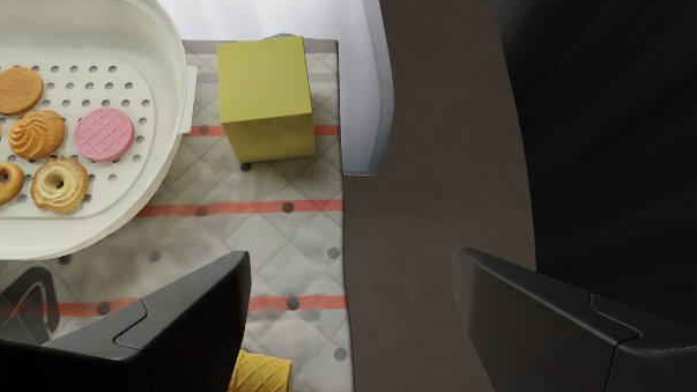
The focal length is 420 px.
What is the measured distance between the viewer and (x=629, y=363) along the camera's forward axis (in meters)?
0.054

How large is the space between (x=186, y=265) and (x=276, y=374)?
4.23 inches

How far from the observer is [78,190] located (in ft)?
0.964

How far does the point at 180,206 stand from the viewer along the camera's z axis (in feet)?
1.000

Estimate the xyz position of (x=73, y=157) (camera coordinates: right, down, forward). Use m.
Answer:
(-0.208, -0.029, 0.304)

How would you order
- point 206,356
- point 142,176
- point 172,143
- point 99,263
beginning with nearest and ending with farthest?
point 206,356
point 172,143
point 99,263
point 142,176

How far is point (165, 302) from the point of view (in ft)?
0.221

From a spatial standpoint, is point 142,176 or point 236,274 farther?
point 142,176

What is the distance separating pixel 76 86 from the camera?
32.8cm

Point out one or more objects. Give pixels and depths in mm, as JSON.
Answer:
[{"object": "pink round cookie", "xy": [102, 146], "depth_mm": 305}, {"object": "ring shaped brown cookie", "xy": [51, 187], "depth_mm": 294}, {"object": "flat round brown cookie", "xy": [16, 95], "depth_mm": 317}, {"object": "brown pretzel", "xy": [5, 193], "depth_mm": 288}]

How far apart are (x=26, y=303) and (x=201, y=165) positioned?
153mm

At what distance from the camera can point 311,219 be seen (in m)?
0.308

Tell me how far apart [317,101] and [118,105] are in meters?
0.159

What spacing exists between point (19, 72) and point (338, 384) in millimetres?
345

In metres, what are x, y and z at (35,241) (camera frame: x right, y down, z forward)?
(-0.221, 0.032, 0.282)

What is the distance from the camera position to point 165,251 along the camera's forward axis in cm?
29.4

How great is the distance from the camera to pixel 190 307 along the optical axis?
6.6cm

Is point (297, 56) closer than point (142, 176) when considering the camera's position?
Yes
